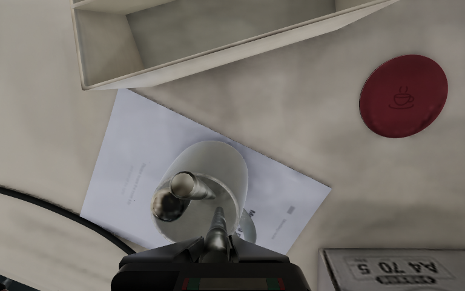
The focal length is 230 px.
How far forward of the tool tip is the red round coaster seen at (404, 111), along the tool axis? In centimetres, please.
10.7cm in the pointing direction.
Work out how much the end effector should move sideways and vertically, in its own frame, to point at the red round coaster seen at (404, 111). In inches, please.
Move 8.0in to the right and 4.0in up.
